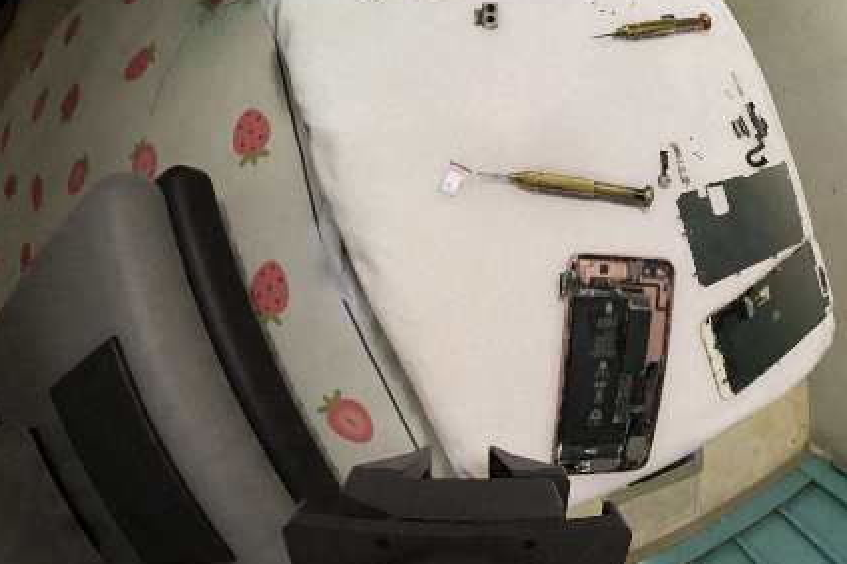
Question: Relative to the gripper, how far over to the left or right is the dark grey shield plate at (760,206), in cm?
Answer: right 23.2 cm

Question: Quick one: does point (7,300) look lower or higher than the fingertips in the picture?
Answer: higher

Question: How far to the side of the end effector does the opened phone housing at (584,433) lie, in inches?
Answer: right 3.4 in

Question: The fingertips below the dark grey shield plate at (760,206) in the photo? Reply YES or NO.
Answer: YES

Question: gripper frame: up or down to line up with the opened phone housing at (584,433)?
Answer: down

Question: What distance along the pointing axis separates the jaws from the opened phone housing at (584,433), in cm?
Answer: ~5.8 cm

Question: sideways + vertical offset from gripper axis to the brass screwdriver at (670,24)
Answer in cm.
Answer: right 15.4 cm, up 28.8 cm

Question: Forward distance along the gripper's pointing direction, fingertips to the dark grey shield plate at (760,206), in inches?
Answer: ~2.4 in

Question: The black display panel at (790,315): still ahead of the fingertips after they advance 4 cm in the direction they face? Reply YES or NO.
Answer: YES

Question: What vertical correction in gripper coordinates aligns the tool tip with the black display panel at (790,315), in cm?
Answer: up 6.8 cm

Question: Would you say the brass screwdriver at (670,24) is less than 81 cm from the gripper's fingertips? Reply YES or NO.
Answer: YES

